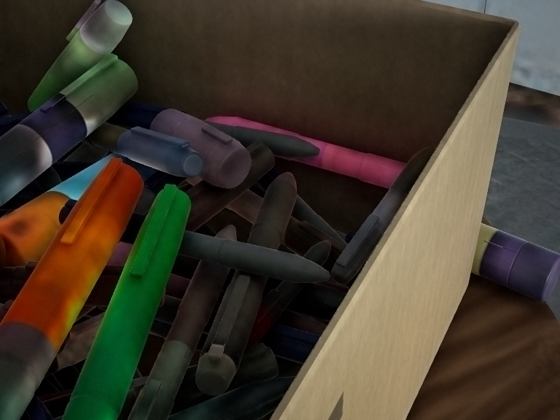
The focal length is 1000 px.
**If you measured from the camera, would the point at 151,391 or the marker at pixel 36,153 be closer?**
The point at 151,391 is closer to the camera.

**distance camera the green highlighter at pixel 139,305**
About 23.8 centimetres.

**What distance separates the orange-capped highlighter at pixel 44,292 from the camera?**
Close to 23.7 centimetres.

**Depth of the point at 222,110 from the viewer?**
35.7 centimetres.

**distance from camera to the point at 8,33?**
Approximately 37.8 centimetres.

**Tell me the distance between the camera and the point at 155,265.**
Around 24.9 centimetres.

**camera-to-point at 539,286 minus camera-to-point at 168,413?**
That's about 10.0 centimetres.

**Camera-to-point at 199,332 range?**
26.3 centimetres.

